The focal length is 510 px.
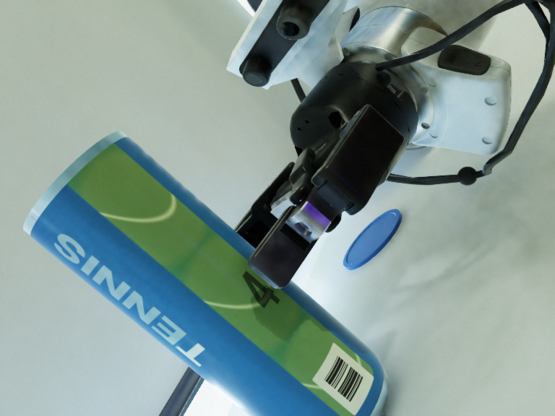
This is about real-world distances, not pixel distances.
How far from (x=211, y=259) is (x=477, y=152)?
0.20 metres

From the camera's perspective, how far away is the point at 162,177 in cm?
26.3

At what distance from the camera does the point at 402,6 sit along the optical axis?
0.34 m

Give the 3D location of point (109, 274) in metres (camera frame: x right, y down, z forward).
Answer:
(-0.082, 0.032, 0.246)

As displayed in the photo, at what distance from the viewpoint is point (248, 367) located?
0.25 metres

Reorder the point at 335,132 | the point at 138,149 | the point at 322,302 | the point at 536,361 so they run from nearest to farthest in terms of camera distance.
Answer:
the point at 536,361 → the point at 138,149 → the point at 335,132 → the point at 322,302

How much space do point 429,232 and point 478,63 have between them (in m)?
0.14

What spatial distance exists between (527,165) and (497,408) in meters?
0.19

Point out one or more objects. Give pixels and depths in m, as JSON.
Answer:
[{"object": "container", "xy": [135, 225], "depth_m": 0.243}, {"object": "blue lid", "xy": [391, 222], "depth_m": 0.480}]

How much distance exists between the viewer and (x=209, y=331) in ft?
0.82

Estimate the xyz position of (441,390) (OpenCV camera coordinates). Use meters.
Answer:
(0.081, 0.090, 0.250)

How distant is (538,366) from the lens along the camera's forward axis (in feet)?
0.69

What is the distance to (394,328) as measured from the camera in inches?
13.08

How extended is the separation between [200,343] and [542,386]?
0.15 metres

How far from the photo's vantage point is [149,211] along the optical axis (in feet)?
0.81

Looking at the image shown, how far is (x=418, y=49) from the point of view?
320 millimetres

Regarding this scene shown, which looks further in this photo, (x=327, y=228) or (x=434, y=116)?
(x=434, y=116)

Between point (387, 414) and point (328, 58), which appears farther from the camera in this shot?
point (328, 58)
